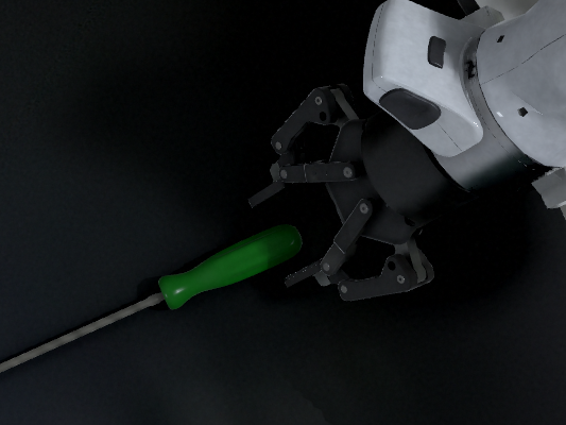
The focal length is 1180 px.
Work out how far the green handled screwdriver seen at (264, 256) is from the camera's viewpoint. Tell me briefly. -> Roughly 0.801 meters.
Work out how far pixel (220, 112) is from the camera's viewpoint. Tell me briefly. -> Roughly 0.839 meters.
Work out how far pixel (21, 41) is from the camera's viewpoint. Tell me briefly. -> Roughly 0.845 meters.
Work out how far pixel (514, 245) is from the camera's viewpoint. Tell me briefly. -> Roughly 0.828 meters.
Work out how far pixel (224, 0) is from the camera's viewpoint. Tell me briefly. -> Roughly 0.850 meters.
Work out how far pixel (251, 28) is from the camera's viewpoint. Tell me briefly. -> Roughly 0.848 meters.
How far is pixel (330, 143) from where the picture was taken? Tell me briefly. -> Close to 0.837 meters.
